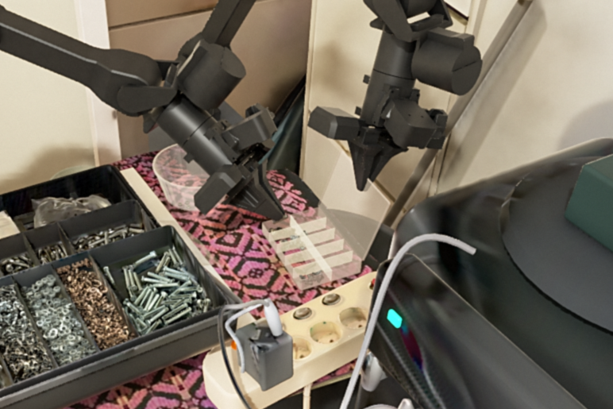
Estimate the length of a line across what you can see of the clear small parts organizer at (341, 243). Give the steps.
Physical span ≈ 16.1 cm
Edges: (287, 269), (376, 186)
Span in pixels = √((376 - 287)² + (269 - 186)²) = 122 px
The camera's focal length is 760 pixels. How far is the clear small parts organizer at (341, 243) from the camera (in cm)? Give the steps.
Depth = focal length · physical span / span in pixels = 760 · 16.1 / 122 = 100.3 cm
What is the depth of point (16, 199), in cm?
101.2
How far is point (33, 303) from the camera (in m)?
0.81
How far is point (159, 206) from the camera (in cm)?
113.2
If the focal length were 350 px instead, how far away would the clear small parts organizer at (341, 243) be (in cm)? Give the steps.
Depth = focal length · physical span / span in pixels = 350 · 16.1 / 122 = 46.2 cm
